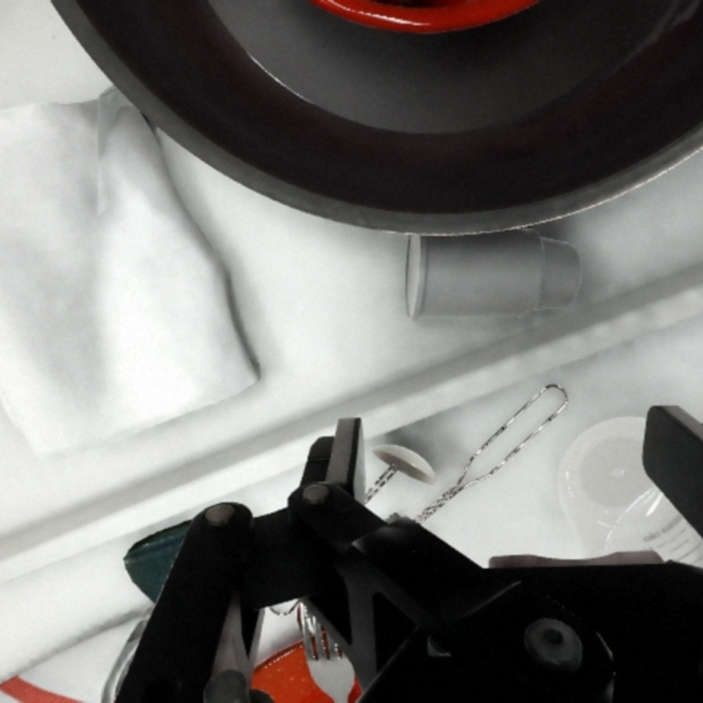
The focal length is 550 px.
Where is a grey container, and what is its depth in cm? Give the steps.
Location: (438, 268)
Edges: (405, 277), (581, 270)
Span in the image = sqrt((581 - 405)^2 + (277 - 270)^2) = 176 px
Actual span: about 7.4 cm
Distance = focal length * actual span / span in the image = 550 * 7.4 / 176 = 23.1 cm
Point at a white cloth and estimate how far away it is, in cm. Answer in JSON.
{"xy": [113, 344], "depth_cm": 24.0}
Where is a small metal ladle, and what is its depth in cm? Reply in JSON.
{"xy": [406, 459], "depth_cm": 25.6}
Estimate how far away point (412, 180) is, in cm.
23.8
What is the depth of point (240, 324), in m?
0.270
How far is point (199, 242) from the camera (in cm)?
25.0
